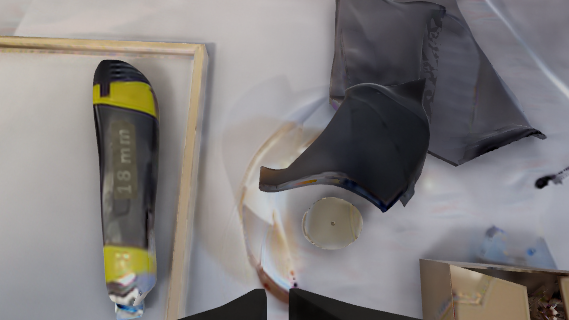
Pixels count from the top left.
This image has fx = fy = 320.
does the grey cloth seen at [422, 82] fall within 10 inches of gripper tips yep
Give the end-effector-frame move to the spot at pixel [391, 11], all three parts. Measure in inches. right 3.6, then up 5.4, then forward 6.2
Does the small pale disc seen at [322, 226] lie left or right of the jaws? right
Should the end effector go left or right so it's aligned with the spot at pixel [339, 169]? right
Q: how far are the fingertips from the spot at pixel [22, 89] (inches)? Leave out the unit. 9.6
How much reach is still needed along the approach axis to get level with the small pale disc seen at [322, 226] (inches)? Leave out the unit. 4.3
Compute the up-down displacement of the spot at pixel [339, 169] from the gripper's pointing axis in the gripper frame. Measure in inches. up 1.3
Forward distance along the gripper's axis, fingertips to the spot at pixel [339, 169] (inches)? Leave out the unit. 2.3
